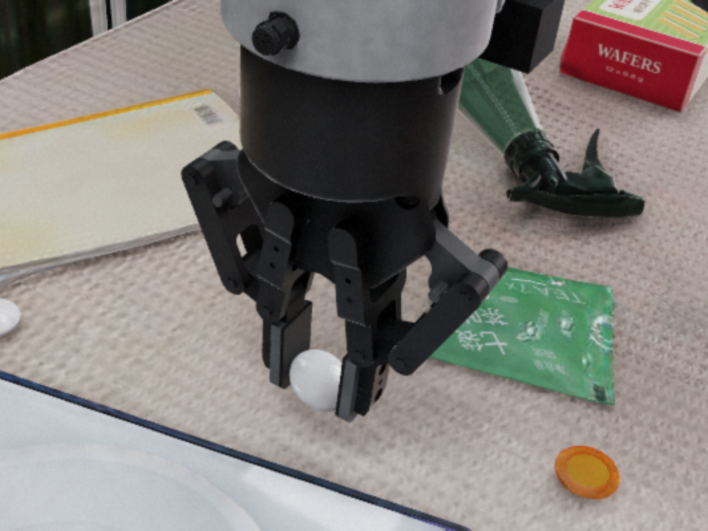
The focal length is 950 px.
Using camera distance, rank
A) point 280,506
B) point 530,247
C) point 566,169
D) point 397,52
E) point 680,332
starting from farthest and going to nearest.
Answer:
point 566,169 → point 530,247 → point 680,332 → point 280,506 → point 397,52

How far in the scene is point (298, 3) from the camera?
265 mm

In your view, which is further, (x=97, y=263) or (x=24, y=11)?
(x=24, y=11)

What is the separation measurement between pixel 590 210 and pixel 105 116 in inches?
12.75

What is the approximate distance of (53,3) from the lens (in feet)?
3.492

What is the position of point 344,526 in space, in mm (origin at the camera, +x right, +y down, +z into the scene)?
(-4, 110, 398)

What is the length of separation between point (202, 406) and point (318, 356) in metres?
0.070

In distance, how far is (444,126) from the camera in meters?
0.312

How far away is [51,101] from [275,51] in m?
0.440

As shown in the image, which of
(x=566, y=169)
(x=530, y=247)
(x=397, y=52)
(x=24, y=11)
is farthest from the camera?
(x=24, y=11)

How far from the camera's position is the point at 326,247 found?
356 millimetres

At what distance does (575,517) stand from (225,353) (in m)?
0.186

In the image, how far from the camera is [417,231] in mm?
330

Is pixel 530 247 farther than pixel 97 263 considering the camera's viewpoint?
Yes

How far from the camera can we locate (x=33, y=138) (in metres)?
0.606

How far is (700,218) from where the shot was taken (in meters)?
0.612

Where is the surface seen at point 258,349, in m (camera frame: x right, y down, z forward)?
(-0.049, 0.043, 0.483)

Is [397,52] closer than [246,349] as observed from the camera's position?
Yes

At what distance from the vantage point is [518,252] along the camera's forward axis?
0.567 meters

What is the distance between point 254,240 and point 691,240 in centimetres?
31.5

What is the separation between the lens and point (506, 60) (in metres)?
0.349

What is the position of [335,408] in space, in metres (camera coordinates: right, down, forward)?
(-0.008, 0.062, 0.409)

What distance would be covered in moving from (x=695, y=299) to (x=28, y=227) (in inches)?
15.00
